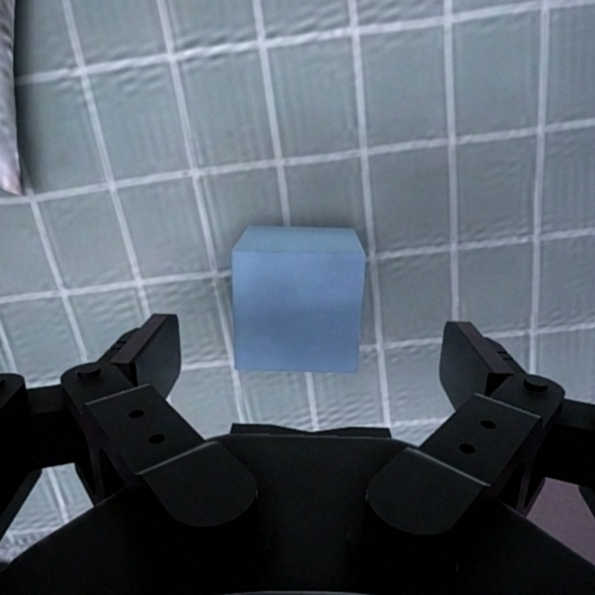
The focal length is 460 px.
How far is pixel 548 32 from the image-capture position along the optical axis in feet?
0.626

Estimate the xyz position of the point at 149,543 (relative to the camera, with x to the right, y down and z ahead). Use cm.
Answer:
(-2.0, 3.3, 6.3)

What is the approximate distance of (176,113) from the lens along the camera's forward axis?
0.205 meters

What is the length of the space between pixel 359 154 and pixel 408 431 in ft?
0.500

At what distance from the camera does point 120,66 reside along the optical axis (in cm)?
20.0

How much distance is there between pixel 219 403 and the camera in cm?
25.5

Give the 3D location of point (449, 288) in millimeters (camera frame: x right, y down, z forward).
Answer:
(76, -4, 230)

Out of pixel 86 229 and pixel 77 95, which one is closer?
pixel 77 95

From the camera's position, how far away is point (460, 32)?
0.629ft

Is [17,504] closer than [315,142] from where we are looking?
Yes

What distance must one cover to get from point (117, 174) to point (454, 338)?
0.168m

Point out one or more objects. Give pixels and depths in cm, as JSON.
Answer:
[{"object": "light blue cube", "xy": [318, 298], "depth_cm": 17.9}]

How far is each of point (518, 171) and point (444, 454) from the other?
0.179 meters

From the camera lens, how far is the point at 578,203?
21.4 cm

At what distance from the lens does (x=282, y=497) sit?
7.1 cm

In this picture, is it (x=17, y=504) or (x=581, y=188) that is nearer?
(x=17, y=504)

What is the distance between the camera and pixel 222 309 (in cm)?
23.6

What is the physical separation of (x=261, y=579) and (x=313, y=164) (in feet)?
0.596
